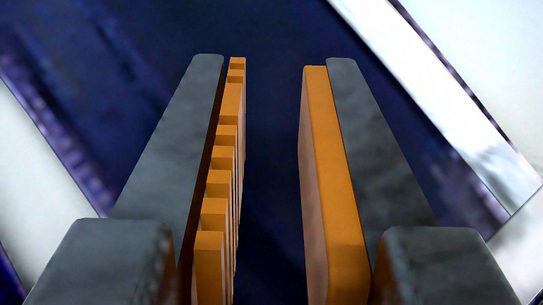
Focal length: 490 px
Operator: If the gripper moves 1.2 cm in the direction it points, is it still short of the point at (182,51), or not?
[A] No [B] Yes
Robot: B
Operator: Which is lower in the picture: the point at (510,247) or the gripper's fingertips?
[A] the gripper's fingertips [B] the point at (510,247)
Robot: B
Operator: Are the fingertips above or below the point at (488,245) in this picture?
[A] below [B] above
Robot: B
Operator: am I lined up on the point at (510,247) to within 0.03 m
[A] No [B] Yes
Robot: A
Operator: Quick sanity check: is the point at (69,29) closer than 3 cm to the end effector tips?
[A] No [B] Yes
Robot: A
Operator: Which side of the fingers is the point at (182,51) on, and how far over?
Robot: left by 0.7 in
